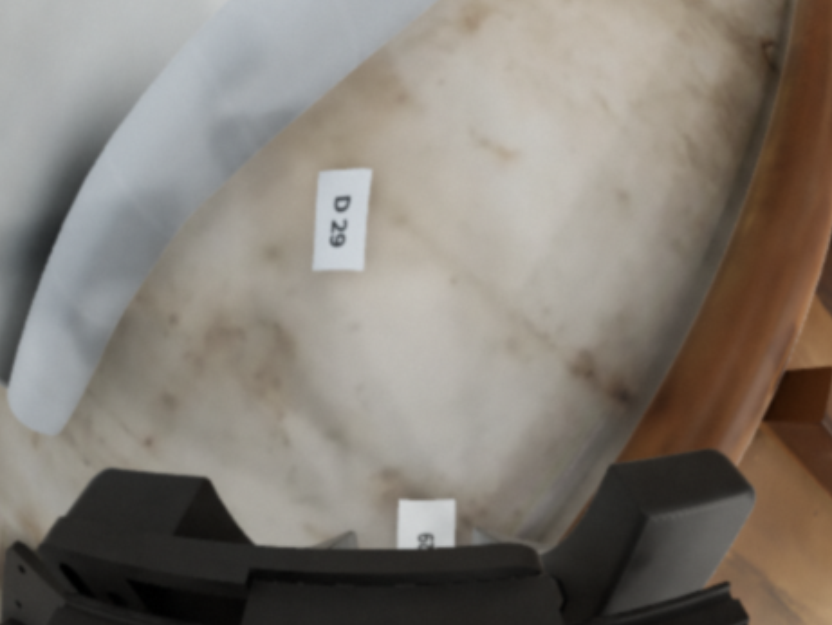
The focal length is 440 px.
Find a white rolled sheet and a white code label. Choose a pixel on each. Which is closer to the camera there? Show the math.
White rolled sheet: pixel (91, 55), depth ~ 9.8 cm
White code label: pixel (338, 228), depth ~ 14.8 cm
Compare the depths: 9.8 < 14.8
Closer: white rolled sheet
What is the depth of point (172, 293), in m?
0.152
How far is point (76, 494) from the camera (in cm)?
15.9
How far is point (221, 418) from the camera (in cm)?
15.7
